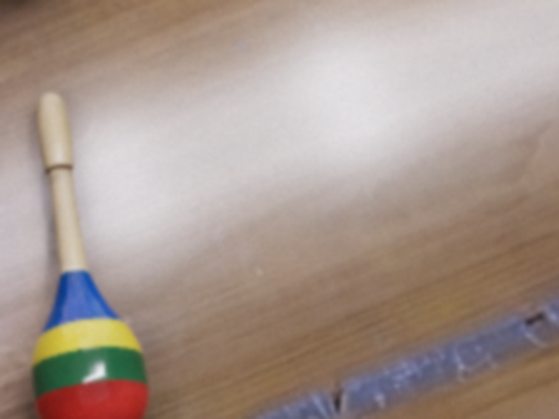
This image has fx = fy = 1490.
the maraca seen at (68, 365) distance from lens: 702 millimetres
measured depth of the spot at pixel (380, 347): 779 millimetres
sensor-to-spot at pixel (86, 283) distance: 737 millimetres
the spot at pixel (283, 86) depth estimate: 807 millimetres
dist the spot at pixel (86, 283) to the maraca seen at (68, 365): 51 millimetres
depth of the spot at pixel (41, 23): 799 millimetres
